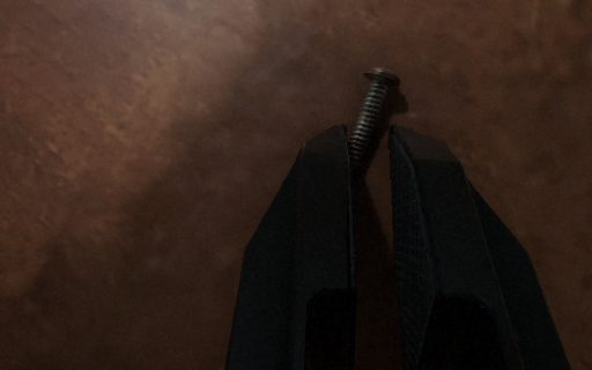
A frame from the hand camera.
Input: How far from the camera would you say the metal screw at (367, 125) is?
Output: 0.10 m.
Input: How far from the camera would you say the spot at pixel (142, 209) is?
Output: 0.11 m.
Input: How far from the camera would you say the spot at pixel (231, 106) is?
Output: 0.11 m.
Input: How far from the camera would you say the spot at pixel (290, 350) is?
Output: 0.05 m.
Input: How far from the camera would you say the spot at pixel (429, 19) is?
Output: 0.11 m.
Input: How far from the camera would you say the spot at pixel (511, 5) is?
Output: 0.11 m.
